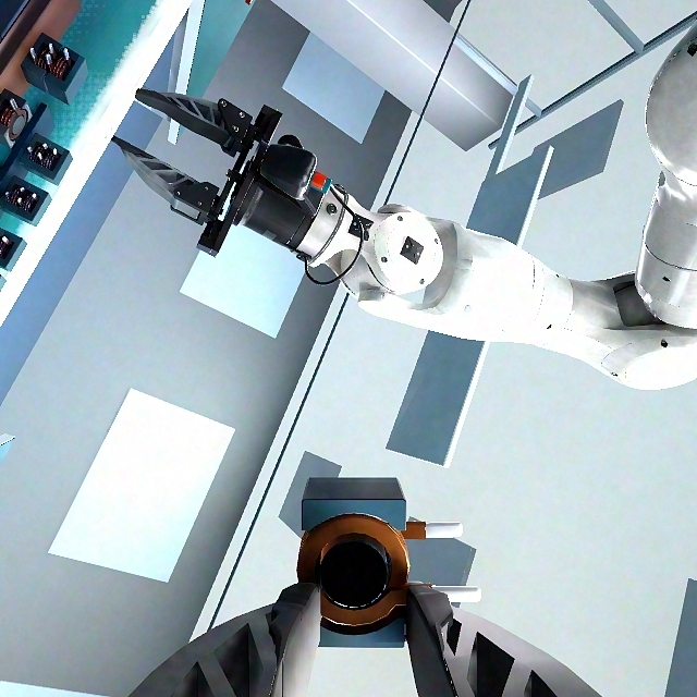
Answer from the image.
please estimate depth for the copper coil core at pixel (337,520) 4.0 inches
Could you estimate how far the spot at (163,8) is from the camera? 26.0 inches
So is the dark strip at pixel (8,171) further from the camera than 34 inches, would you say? no
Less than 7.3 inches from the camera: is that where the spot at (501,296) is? no
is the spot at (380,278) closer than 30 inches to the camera yes
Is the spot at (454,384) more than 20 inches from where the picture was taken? yes
